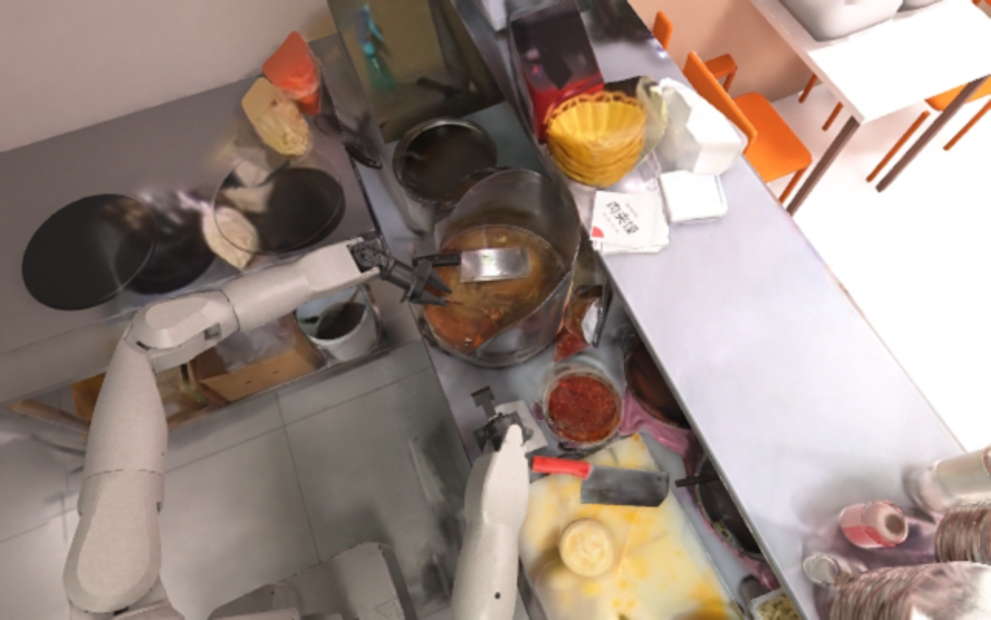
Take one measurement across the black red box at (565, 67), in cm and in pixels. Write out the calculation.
Physical size ≈ 17.4 cm
Edge pixels: (520, 83), (595, 58)
Size in the image = √((595 − 520)² + (83 − 58)²) = 79 px
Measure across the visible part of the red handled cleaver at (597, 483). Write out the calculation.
Physical size ≈ 8.2 cm
Edge pixels: (595, 503), (600, 465)
Size in the image = √((600 − 595)² + (503 − 465)²) = 38 px
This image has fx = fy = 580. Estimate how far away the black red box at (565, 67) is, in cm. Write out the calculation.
Distance = focal length × physical size / size in the image = 580 × 17.4 / 79 = 127.7 cm
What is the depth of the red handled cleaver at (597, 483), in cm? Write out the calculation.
Distance = focal length × physical size / size in the image = 580 × 8.2 / 38 = 125.2 cm
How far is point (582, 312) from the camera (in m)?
1.30
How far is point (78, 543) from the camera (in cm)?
83.4
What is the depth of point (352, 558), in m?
1.77
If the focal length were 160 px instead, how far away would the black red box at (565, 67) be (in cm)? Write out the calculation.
Distance = focal length × physical size / size in the image = 160 × 17.4 / 79 = 35.2 cm
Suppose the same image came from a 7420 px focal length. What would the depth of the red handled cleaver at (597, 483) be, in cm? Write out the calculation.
Distance = focal length × physical size / size in the image = 7420 × 8.2 / 38 = 1601.2 cm
